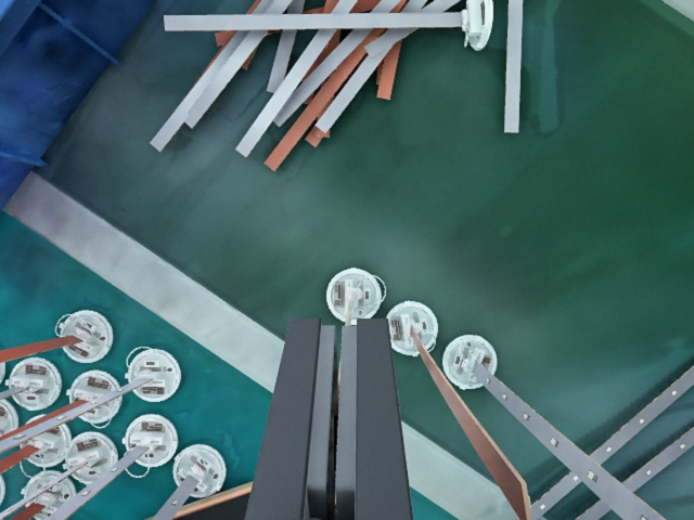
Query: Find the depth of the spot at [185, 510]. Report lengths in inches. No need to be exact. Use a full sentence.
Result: The camera is separated from the spot at [185, 510] by 15 inches.
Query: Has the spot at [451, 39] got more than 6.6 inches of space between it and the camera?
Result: yep
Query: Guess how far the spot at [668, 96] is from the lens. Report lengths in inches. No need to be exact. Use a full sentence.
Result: From the viewpoint of this photo, the spot at [668, 96] is 15 inches away.
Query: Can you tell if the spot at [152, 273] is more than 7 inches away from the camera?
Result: yep
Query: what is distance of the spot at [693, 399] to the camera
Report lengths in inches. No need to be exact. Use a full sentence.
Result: The z-distance from the camera to the spot at [693, 399] is 15 inches.
